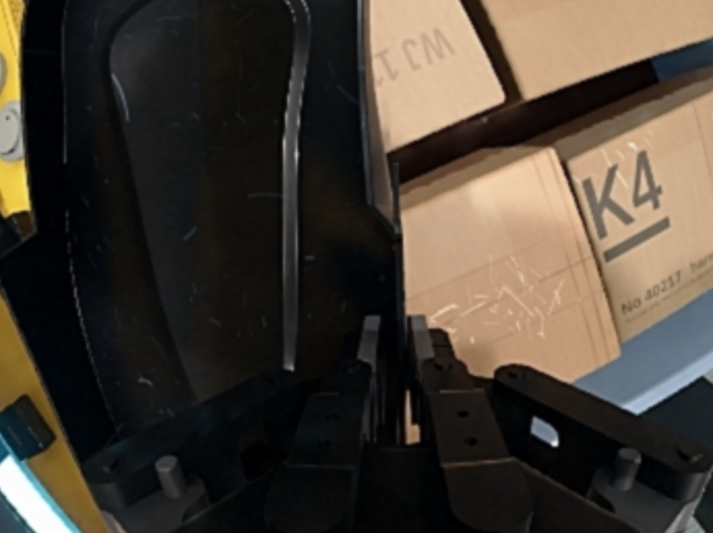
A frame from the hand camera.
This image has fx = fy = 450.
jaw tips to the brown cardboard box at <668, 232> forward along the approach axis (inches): 5.4
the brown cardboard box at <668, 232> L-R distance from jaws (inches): 7.7 right
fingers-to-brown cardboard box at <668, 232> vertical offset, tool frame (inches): 0.8 up
